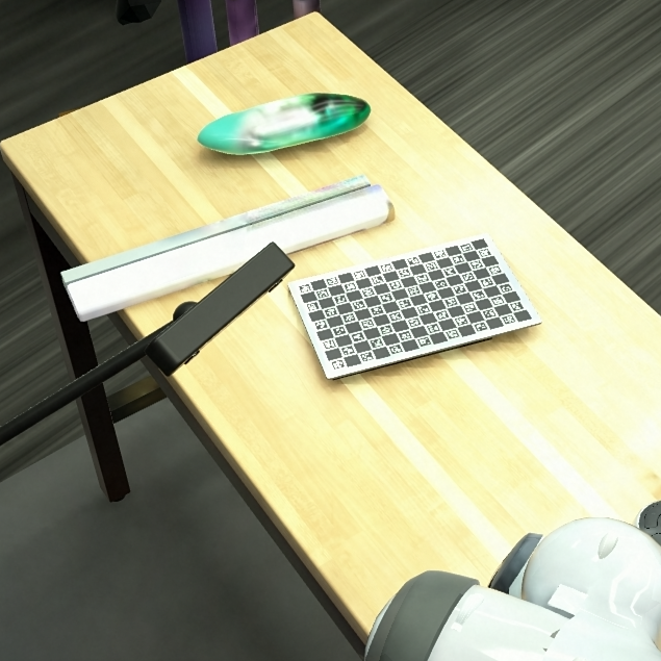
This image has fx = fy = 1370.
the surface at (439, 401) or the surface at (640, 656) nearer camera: the surface at (640, 656)
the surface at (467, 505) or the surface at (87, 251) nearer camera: the surface at (467, 505)
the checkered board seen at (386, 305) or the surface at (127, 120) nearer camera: the checkered board seen at (386, 305)
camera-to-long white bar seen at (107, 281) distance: 192 cm
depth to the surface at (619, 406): 176 cm
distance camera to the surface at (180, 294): 193 cm
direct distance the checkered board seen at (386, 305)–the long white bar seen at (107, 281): 39 cm
